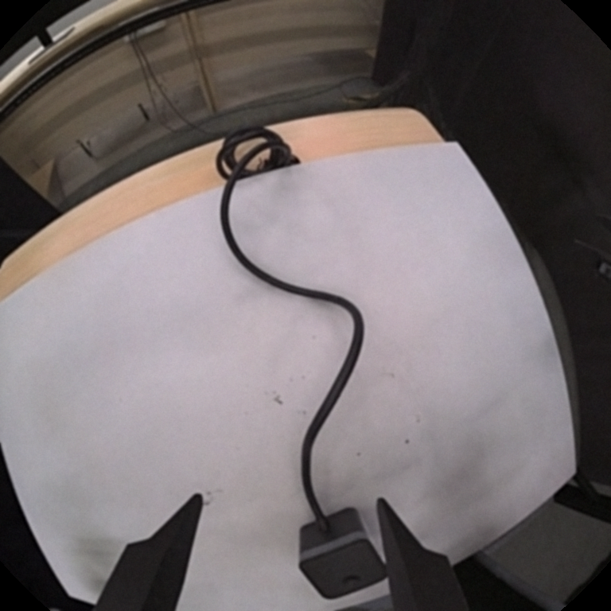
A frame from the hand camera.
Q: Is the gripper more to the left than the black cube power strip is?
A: yes
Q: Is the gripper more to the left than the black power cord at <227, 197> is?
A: no
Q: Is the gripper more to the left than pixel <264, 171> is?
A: no
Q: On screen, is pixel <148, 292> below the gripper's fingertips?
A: no
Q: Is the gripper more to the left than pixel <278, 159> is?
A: no
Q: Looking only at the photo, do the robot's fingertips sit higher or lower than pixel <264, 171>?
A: lower
